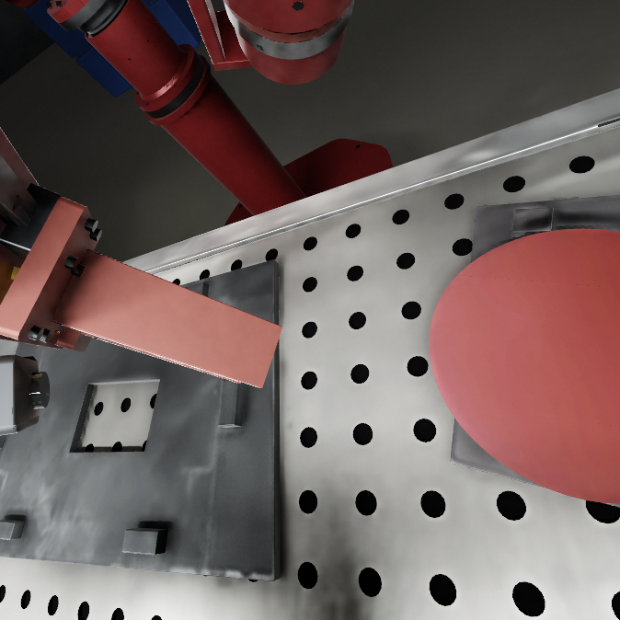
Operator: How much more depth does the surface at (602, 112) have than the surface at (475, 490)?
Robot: Along the depth axis, the surface at (602, 112) lies beyond the surface at (475, 490) by 1.6in.
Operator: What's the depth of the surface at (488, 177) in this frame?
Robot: The camera depth at the surface at (488, 177) is 9.2in.
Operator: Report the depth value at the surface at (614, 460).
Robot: Relative to the camera, the surface at (614, 460) sits at a depth of 5.5in.
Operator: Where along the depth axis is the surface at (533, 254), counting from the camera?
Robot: The distance from the camera to the surface at (533, 254) is 7.3in.
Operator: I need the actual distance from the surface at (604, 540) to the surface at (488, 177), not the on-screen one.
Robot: The direct distance between the surface at (604, 540) and the surface at (488, 177) works out to 7.8in.
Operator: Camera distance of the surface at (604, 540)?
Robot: Relative to the camera, the surface at (604, 540) sits at a depth of 5.7in.
